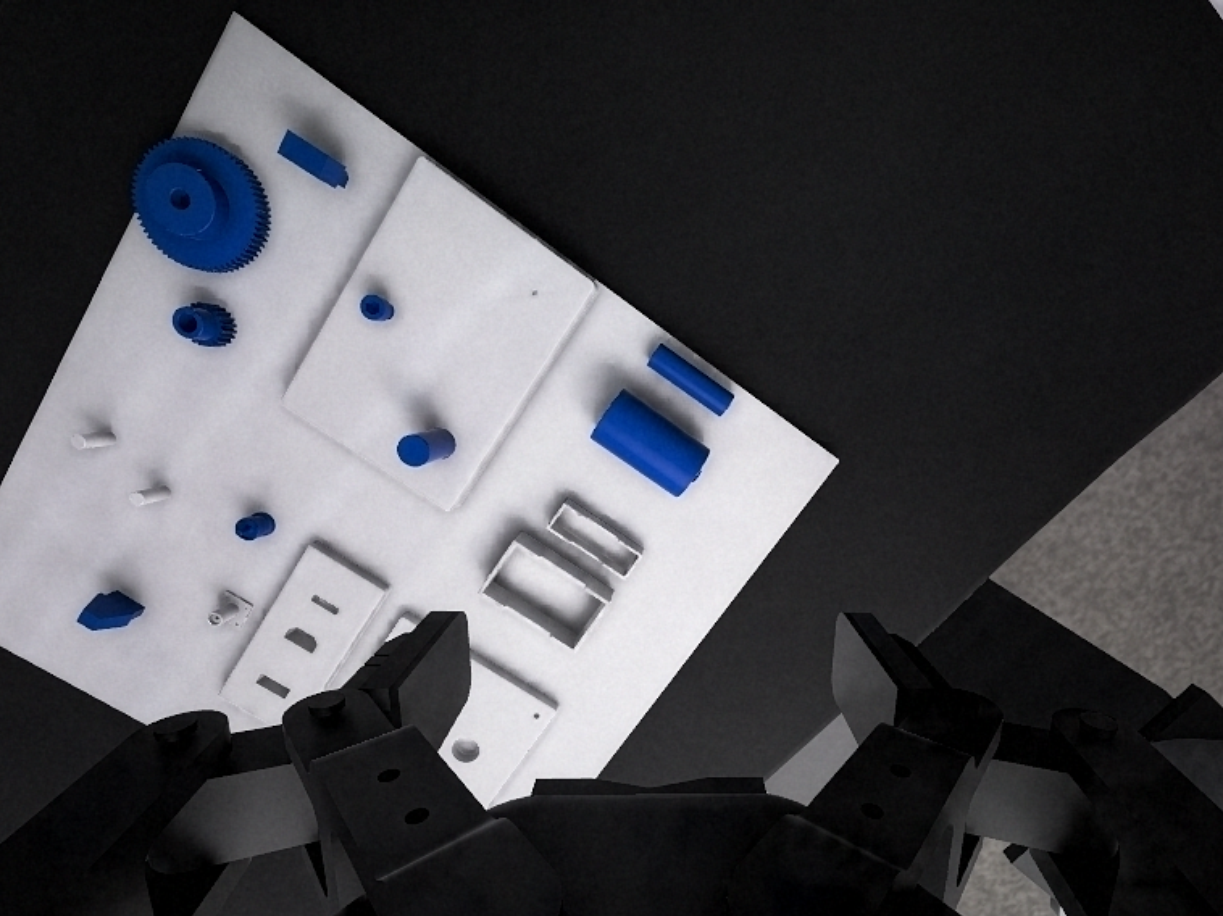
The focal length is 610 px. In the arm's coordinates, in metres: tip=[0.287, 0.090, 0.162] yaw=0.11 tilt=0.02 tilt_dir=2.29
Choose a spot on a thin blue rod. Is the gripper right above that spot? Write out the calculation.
Thin blue rod: at (705, 384)
Where the gripper would land: (663, 484)
Gap right in the image ≈ 0.022 m
Gap up in the image ≈ 0.058 m
Image right, in the arm's axes = (cos(yaw), sin(yaw)) = (cos(0.11), sin(0.11)) = (0.994, 0.110)
Image up, in the arm's axes = (-sin(yaw), cos(yaw)) = (-0.110, 0.994)
Move = gap right × image right + gap up × image up = 0.022 × (0.994, 0.110) + 0.058 × (-0.110, 0.994) = (0.015, 0.060) m
Goal = tip + move = (0.287, 0.090) + (0.015, 0.060) = (0.302, 0.150) m
Length of the move = √(0.015² + 0.060²) = 0.062 m
Lined up (within 0.02 m)? 0.062 ≥ 0.02, so no
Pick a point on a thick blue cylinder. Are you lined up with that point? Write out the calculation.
Thick blue cylinder: at (665, 462)
Where the gripper would land: (663, 484)
Gap right in the image ≈ 0.001 m
Gap up in the image ≈ 0.018 m
Image right, in the arm's axes = (cos(yaw), sin(yaw)) = (cos(0.11), sin(0.11)) = (0.994, 0.110)
Image up, in the arm's axes = (-sin(yaw), cos(yaw)) = (-0.110, 0.994)
Move = gap right × image right + gap up × image up = 0.001 × (0.994, 0.110) + 0.018 × (-0.110, 0.994) = (-0.001, 0.018) m
Goal = tip + move = (0.287, 0.090) + (-0.001, 0.018) = (0.286, 0.108) m
Length of the move = √((-0.001)² + 0.018²) = 0.018 m
Lined up (within 0.02 m)? 0.018 < 0.02, so yes
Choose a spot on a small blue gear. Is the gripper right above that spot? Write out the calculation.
Small blue gear: at (202, 320)
Where the gripper would land: (663, 484)
Gap right in the image ≈ -0.236 m
Gap up in the image ≈ 0.085 m
Image right, in the arm's axes = (cos(yaw), sin(yaw)) = (cos(0.11), sin(0.11)) = (0.994, 0.110)
Image up, in the arm's axes = (-sin(yaw), cos(yaw)) = (-0.110, 0.994)
Move = gap right × image right + gap up × image up = -0.236 × (0.994, 0.110) + 0.085 × (-0.110, 0.994) = (-0.244, 0.059) m
Goal = tip + move = (0.287, 0.090) + (-0.244, 0.059) = (0.043, 0.149) m
Length of the move = √((-0.244)² + 0.059²) = 0.251 m
Lined up (within 0.02 m)? 0.251 ≥ 0.02, so no
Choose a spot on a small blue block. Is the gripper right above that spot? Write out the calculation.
Small blue block: at (123, 612)
Where the gripper would land: (663, 484)
Gap right in the image ≈ -0.310 m
Gap up in the image ≈ -0.076 m
Image right, in the arm's axes = (cos(yaw), sin(yaw)) = (cos(0.11), sin(0.11)) = (0.994, 0.110)
Image up, in the arm's axes = (-sin(yaw), cos(yaw)) = (-0.110, 0.994)
Move = gap right × image right + gap up × image up = -0.310 × (0.994, 0.110) + (-0.076) × (-0.110, 0.994) = (-0.300, -0.110) m
Goal = tip + move = (0.287, 0.090) + (-0.300, -0.110) = (-0.013, -0.020) m
Length of the move = √((-0.300)² + (-0.110)²) = 0.320 m
Lined up (within 0.02 m)? 0.320 ≥ 0.02, so no
